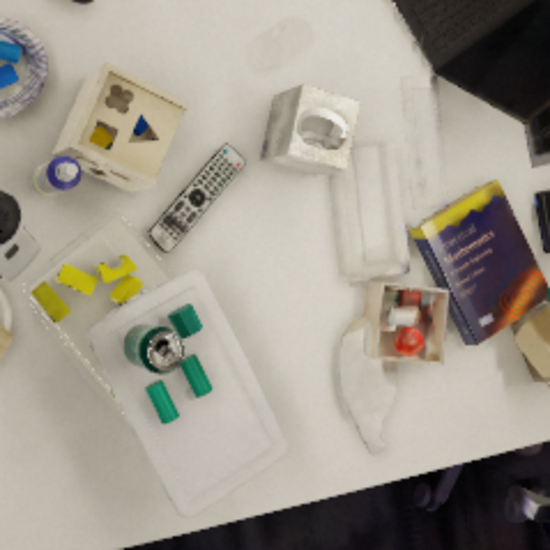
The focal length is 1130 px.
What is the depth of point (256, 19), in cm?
191.4
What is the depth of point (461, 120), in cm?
205.5
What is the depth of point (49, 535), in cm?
173.5
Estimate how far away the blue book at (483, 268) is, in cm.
205.6
